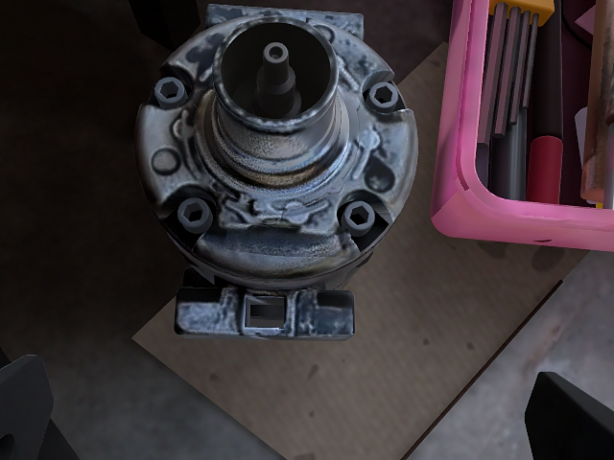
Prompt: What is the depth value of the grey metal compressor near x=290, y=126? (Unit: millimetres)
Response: 170

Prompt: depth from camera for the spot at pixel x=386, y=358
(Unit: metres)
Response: 0.373

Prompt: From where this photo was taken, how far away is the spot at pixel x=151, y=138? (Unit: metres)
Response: 0.213

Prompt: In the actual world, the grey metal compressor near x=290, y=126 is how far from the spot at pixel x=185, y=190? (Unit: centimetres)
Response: 6.0

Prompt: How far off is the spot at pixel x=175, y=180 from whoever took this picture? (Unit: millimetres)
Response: 209

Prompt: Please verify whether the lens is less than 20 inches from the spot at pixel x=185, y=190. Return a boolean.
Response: True

